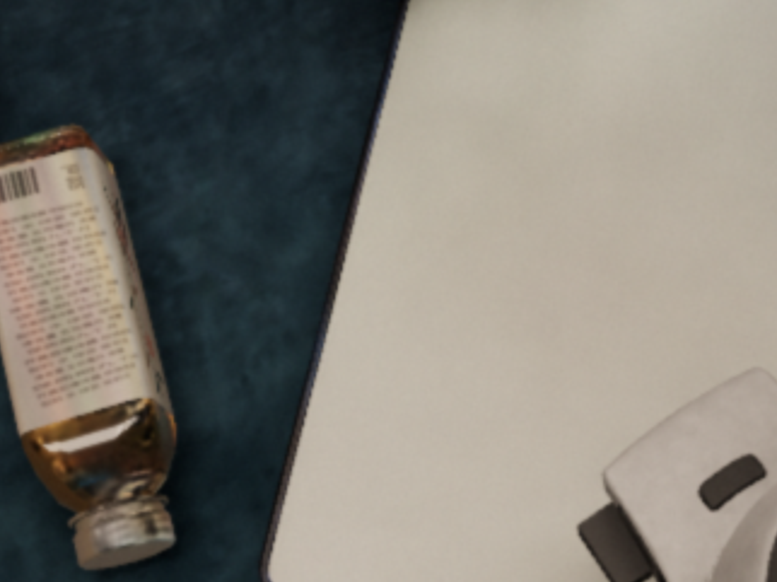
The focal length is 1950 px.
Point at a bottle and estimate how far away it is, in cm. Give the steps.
Position in the image: (44, 339)
Opposite edges: (27, 135), (114, 499)
Span in the image = sqrt((114 - 27)^2 + (499 - 135)^2) = 374 px
Real span: about 15.9 cm
Distance = focal length * real span / span in the image = 1950 * 15.9 / 374 = 82.9 cm
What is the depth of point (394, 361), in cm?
81.1
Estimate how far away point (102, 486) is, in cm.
78.9
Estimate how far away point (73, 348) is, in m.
0.799
